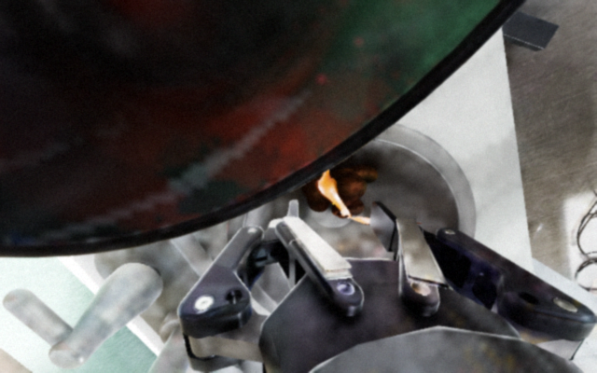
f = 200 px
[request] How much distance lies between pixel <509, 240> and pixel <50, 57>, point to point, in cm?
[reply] Approximately 25.0 cm
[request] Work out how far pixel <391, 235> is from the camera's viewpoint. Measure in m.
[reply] Approximately 0.131 m
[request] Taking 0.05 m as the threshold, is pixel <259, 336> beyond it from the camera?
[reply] Yes
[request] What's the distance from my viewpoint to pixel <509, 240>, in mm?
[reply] Approximately 137 mm
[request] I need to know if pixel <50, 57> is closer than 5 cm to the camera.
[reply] No
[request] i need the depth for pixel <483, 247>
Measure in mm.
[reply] Approximately 101 mm
